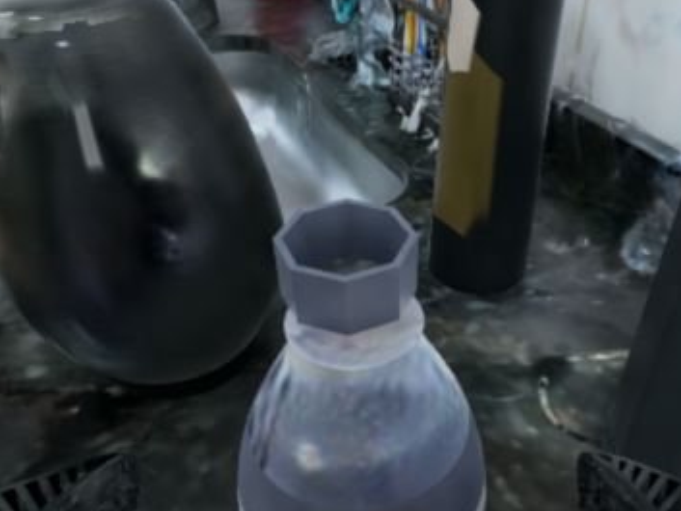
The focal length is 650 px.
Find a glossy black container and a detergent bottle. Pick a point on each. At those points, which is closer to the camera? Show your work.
Glossy black container: at (76, 155), depth ≈ 24.9 cm
Detergent bottle: at (375, 502), depth ≈ 11.2 cm
Depths: 11.2 < 24.9
Closer to the camera: detergent bottle
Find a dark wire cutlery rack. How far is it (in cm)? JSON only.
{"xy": [392, 89], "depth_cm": 62.0}
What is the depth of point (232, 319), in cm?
31.3
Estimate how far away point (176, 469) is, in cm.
32.2
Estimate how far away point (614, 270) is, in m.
0.446
